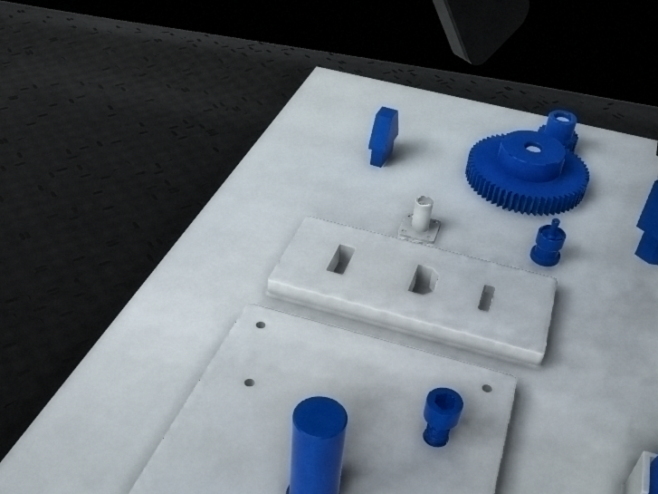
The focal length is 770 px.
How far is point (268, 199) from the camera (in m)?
0.377
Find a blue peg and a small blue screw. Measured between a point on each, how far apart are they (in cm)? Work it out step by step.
Blue peg: pixel (314, 438), depth ≈ 21.5 cm
Small blue screw: pixel (449, 407), depth ≈ 26.1 cm
Gap in the image plane ≈ 4.4 cm
Depth gap = 26.1 - 21.5 = 4.6 cm
Distance = √(gap in the image plane² + depth gap²) = √(4.4² + 4.6²) = 6.4 cm
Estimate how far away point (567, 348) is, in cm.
31.8
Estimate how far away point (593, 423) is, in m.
0.290
